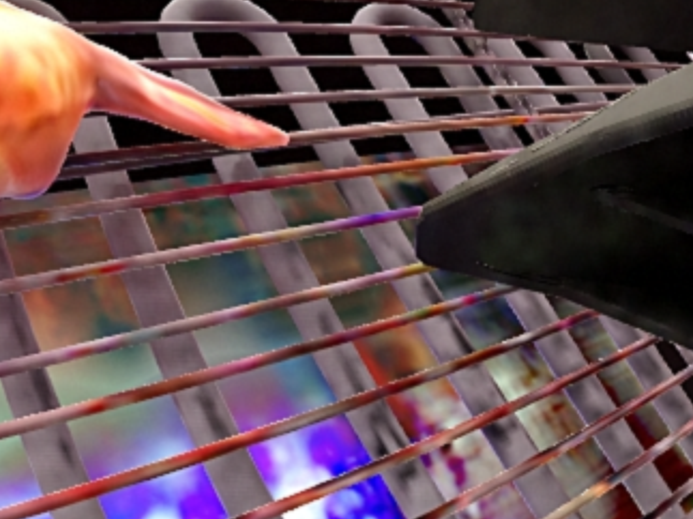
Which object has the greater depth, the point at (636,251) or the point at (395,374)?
the point at (395,374)
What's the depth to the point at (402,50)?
approximately 44.7 cm
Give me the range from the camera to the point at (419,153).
approximately 31.6 cm
